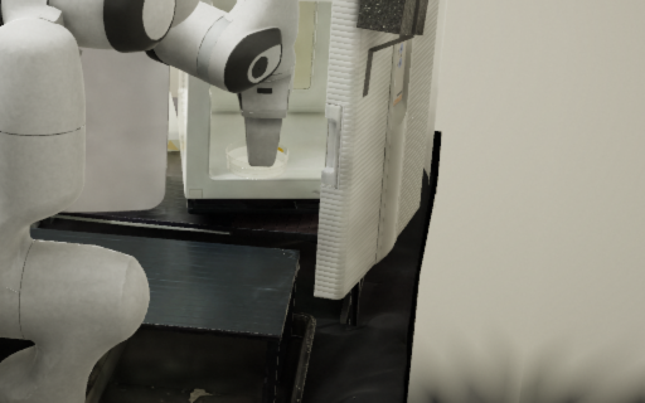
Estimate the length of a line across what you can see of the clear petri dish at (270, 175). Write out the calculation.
Physical span: about 8.7 cm
Edge pixels: (228, 170), (285, 171)
Apparent span = sqrt((285 - 228)^2 + (171 - 170)^2) = 57 px
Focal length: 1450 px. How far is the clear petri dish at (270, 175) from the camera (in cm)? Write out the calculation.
Depth = focal length * physical span / apparent span = 1450 * 8.7 / 57 = 221.3 cm
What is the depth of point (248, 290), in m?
2.032
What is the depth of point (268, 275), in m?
2.075
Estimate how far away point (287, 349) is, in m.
2.178
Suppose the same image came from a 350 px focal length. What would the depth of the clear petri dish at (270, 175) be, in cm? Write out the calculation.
Depth = focal length * physical span / apparent span = 350 * 8.7 / 57 = 53.4 cm
